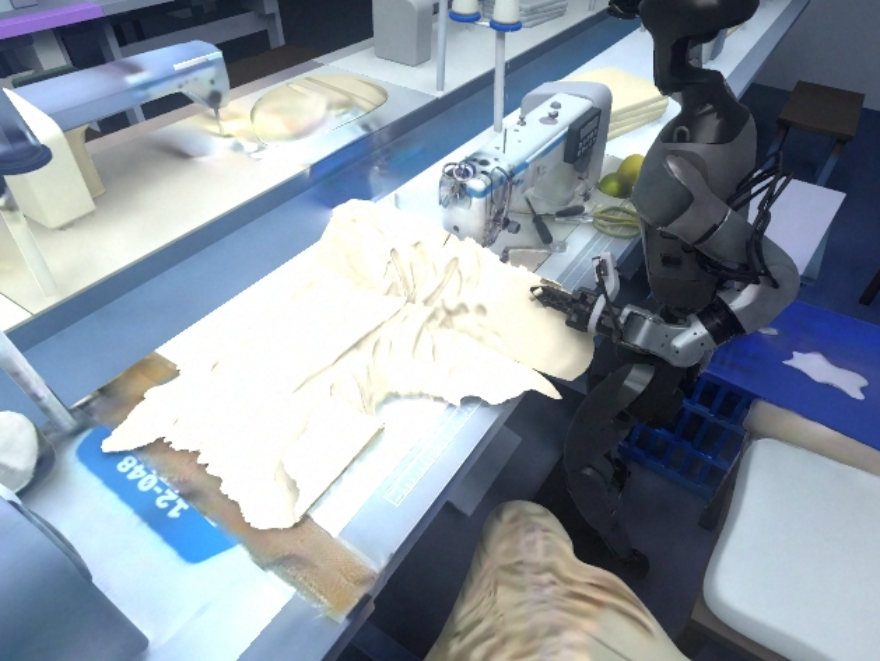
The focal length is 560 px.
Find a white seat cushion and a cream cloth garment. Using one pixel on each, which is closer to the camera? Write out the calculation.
White seat cushion: pixel (793, 544), depth ≈ 98.6 cm
Cream cloth garment: pixel (286, 377), depth ≈ 78.8 cm
Compare the depths: 78.8 < 98.6
Closer: cream cloth garment
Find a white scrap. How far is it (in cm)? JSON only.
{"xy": [800, 362], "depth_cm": 136.4}
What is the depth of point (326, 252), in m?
1.015
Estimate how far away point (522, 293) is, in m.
0.875
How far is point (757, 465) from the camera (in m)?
1.102
